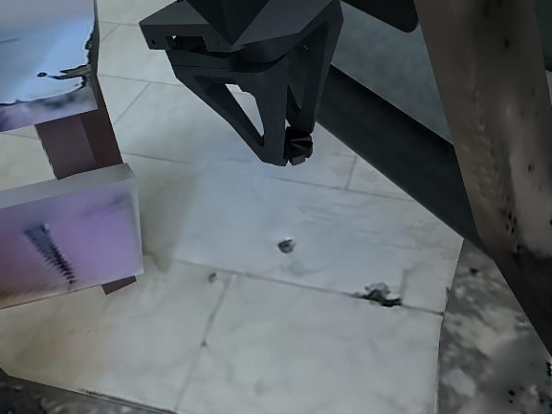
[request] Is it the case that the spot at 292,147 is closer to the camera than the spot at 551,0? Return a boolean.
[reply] true
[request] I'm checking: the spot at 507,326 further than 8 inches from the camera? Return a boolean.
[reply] true
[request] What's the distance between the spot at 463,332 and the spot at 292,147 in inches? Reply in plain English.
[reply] roughly 8.5 inches
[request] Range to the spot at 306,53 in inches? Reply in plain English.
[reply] Depth: 21.9 inches.
